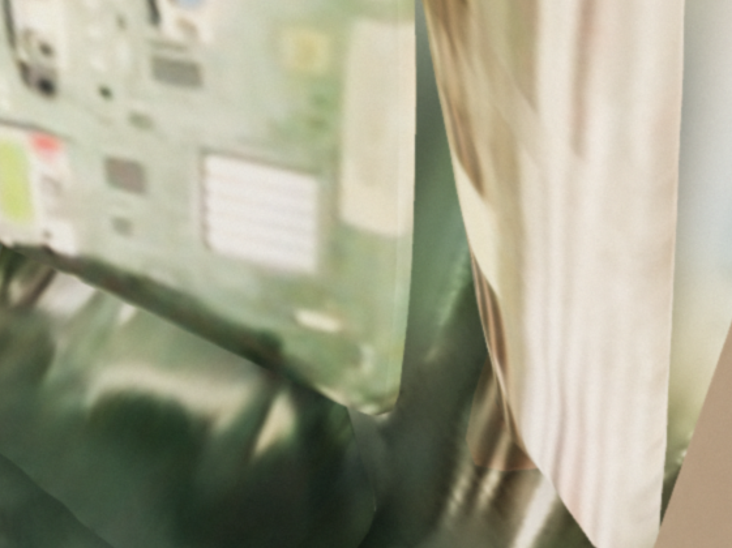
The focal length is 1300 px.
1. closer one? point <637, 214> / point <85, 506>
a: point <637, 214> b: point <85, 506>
a
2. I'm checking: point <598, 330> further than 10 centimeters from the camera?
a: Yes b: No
a
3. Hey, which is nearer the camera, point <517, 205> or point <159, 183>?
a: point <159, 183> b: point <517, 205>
b
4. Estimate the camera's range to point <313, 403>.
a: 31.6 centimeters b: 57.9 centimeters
a
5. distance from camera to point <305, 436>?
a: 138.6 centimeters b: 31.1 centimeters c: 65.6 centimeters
b
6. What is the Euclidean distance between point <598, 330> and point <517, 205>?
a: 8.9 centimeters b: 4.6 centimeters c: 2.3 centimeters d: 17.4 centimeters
c
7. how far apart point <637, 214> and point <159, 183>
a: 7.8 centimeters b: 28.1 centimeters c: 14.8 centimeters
c
